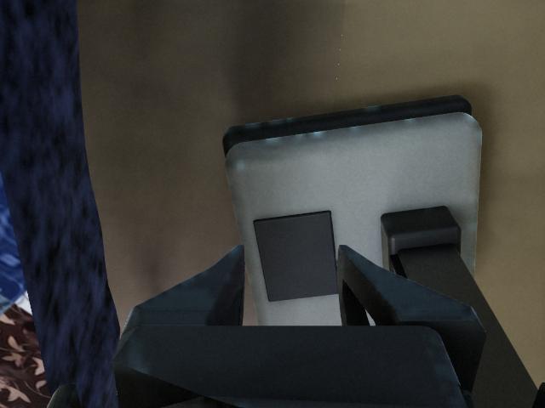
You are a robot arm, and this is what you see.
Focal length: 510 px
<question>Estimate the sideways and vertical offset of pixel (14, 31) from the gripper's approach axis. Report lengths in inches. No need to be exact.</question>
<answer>6 inches left, 2 inches up.</answer>
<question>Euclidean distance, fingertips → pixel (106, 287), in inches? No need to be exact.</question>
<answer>15 inches.</answer>
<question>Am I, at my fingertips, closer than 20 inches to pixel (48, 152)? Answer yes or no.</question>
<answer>Yes.</answer>
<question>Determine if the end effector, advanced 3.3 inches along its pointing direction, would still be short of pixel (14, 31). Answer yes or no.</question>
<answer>Yes.</answer>
